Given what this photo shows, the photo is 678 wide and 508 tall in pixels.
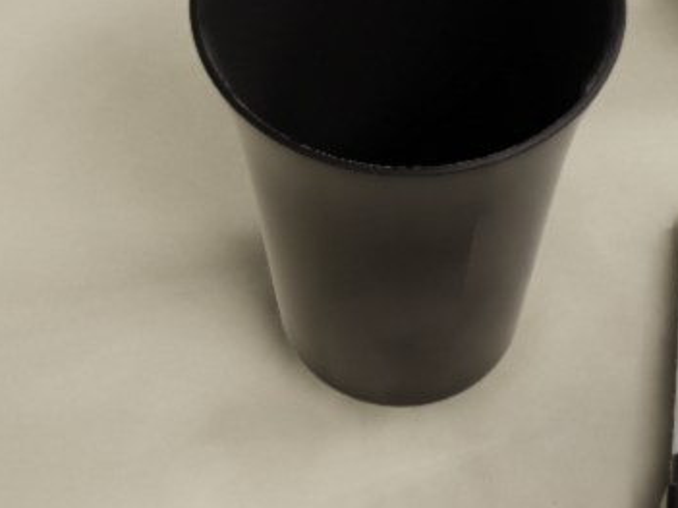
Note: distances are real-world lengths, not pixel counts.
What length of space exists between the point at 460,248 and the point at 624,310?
9.7 cm

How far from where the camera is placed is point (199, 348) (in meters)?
0.395

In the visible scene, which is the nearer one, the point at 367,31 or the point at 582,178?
the point at 367,31

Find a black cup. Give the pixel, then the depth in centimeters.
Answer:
[400,62], 37.0 centimeters

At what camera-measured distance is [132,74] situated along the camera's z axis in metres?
0.441

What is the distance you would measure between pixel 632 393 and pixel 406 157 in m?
0.081

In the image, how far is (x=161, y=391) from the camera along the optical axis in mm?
389

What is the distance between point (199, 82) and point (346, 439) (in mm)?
116

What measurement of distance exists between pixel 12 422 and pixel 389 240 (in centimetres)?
12.5

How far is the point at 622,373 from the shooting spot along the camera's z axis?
389mm

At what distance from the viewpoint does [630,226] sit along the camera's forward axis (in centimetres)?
41.2

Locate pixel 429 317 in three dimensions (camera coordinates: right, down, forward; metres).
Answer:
(0.020, 0.014, 0.341)

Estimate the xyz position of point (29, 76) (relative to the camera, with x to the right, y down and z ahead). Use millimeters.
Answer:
(-85, -49, 441)

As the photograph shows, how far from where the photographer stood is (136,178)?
1.386 feet

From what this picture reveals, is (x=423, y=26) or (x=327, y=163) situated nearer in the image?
(x=327, y=163)

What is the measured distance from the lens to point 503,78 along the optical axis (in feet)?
1.179

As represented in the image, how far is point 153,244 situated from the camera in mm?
411
